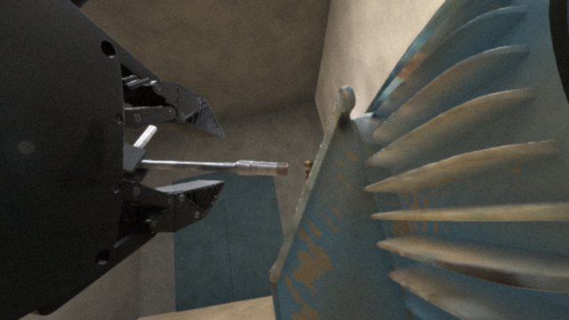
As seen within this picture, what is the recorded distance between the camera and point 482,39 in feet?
0.23

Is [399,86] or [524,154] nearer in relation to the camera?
[524,154]

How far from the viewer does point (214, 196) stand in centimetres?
17.3

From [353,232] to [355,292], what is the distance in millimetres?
33

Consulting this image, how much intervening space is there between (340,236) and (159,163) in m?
0.17

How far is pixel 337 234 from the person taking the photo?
0.416 feet

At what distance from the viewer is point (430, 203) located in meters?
0.10

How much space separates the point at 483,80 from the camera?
69 mm

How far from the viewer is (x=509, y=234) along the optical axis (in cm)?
6.4

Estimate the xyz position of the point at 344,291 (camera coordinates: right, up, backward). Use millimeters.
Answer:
(35, -78, -118)

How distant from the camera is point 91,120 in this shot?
0.200 feet

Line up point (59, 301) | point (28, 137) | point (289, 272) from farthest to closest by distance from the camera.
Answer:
point (289, 272) → point (59, 301) → point (28, 137)

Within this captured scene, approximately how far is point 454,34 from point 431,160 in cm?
5.4

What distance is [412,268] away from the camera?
113 mm

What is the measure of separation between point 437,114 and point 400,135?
2.9 cm

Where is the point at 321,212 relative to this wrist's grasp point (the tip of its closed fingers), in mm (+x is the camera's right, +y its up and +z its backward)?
(95, -35, 66)

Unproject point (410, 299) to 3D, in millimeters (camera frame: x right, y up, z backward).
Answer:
(72, -80, -115)

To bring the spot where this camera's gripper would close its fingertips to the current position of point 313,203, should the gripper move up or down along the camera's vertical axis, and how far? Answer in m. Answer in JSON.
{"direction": "down", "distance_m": 0.030}

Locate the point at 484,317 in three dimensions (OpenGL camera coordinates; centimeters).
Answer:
(6.2, -4.9, -6.2)

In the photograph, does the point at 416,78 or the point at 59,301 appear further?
the point at 416,78

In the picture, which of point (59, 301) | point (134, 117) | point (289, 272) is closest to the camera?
point (59, 301)

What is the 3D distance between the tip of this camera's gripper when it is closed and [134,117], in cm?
10.6

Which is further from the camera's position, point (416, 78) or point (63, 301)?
point (416, 78)

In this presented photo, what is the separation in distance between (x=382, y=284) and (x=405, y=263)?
1.9 cm

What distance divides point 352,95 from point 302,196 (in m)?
0.08

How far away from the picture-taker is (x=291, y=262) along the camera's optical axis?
0.12 m
